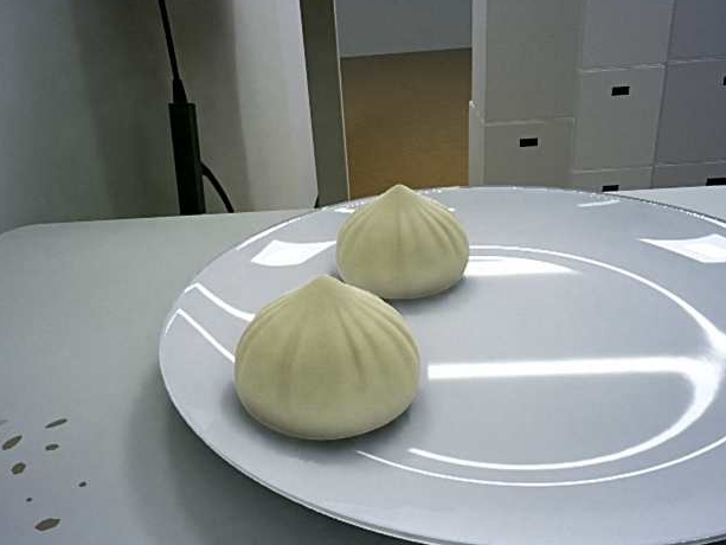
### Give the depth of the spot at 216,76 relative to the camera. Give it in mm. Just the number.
1197

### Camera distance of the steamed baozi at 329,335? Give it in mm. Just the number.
240

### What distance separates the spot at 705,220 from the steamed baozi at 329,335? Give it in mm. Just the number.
248

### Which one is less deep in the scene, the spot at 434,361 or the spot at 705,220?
spot at 434,361

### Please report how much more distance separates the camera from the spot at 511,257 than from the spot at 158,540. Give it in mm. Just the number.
174

